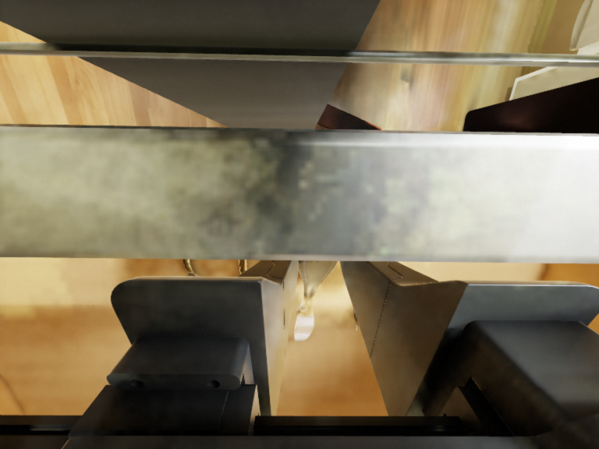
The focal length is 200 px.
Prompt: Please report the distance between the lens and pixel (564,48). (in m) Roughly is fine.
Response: 0.68 m

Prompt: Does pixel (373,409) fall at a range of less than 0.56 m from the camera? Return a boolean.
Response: true

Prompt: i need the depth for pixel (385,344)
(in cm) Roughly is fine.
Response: 6 cm

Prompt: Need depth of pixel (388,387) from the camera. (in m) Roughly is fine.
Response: 0.06 m

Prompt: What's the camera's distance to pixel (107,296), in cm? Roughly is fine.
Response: 26 cm

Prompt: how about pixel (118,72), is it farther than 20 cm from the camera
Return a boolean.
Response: false

